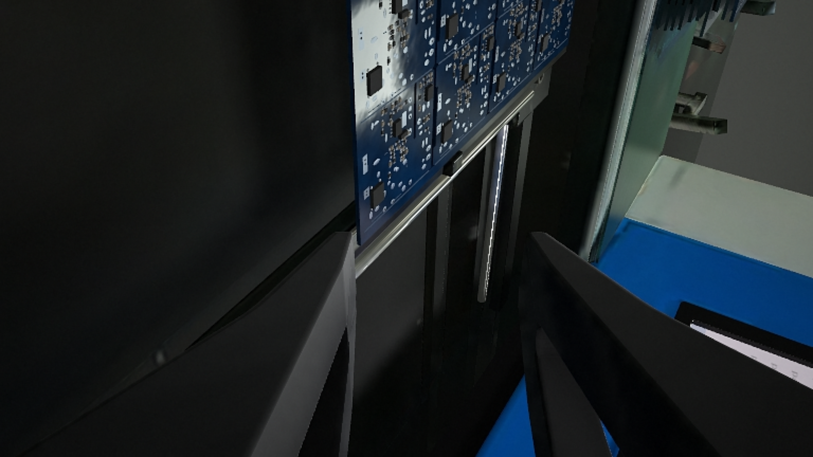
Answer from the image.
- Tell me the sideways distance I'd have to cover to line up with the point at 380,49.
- 13 mm left
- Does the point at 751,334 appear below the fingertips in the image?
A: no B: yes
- B
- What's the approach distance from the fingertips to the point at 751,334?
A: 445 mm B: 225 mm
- B
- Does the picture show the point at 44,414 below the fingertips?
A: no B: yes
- B
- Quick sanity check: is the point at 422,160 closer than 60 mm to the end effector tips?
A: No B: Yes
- A
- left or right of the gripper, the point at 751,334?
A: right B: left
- A
